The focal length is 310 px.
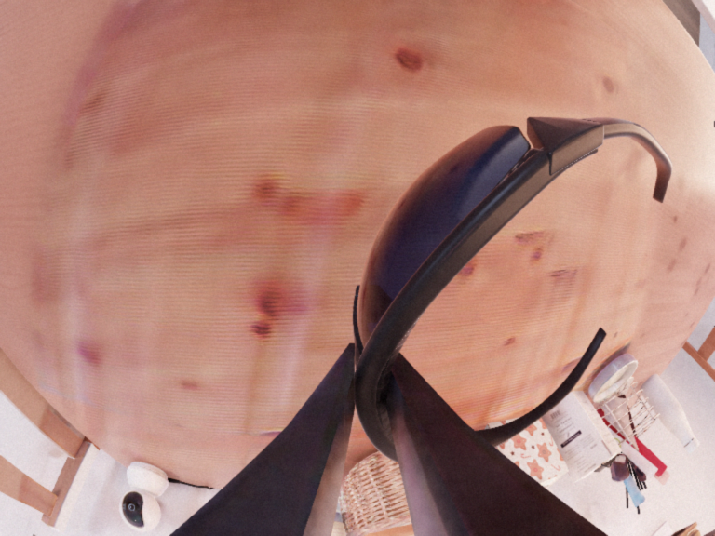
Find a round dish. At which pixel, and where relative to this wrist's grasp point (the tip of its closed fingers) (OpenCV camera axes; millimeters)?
[620,377], offset (449, 163, 283)

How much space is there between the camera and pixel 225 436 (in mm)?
304

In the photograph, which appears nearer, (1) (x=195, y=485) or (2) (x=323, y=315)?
(2) (x=323, y=315)

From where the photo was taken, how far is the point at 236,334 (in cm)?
22.1

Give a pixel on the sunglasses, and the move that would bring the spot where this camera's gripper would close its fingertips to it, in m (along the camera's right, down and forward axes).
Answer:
(498,181), offset (0.022, -0.041, -0.040)

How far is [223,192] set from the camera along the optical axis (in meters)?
0.164

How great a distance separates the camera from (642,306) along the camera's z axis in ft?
0.956

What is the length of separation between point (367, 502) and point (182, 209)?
34.8cm

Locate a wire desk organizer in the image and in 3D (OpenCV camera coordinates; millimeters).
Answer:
(596,407), at (463, 270, 434)

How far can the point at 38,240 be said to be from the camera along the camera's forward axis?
0.500ft

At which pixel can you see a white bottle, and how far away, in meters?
(670,420), 0.363 meters

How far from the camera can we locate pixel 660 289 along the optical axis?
28.3 centimetres

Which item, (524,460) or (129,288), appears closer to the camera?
(129,288)

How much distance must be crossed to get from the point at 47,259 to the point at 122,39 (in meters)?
0.180

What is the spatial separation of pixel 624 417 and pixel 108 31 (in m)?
0.797

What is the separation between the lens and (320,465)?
0.044 meters

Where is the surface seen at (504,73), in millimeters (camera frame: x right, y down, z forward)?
(86, -115, 144)

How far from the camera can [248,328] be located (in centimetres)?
21.9

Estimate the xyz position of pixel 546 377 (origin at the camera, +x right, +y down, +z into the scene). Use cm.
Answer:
(23.6, 13.7, 32.3)

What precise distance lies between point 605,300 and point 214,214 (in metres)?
0.377
